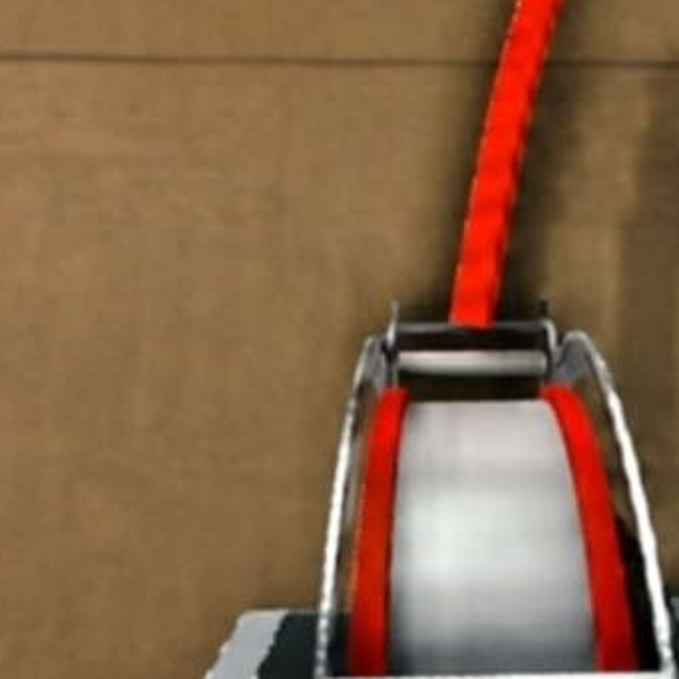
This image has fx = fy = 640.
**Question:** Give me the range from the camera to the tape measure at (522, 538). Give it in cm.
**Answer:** 5.7 cm

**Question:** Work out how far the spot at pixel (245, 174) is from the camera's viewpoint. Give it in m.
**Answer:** 0.116 m

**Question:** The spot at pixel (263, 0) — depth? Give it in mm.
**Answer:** 110 mm

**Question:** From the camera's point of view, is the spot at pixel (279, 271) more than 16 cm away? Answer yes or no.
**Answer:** no

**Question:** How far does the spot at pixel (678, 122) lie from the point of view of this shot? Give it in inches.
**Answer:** 4.0 in

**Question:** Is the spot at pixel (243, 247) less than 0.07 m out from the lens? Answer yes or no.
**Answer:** no

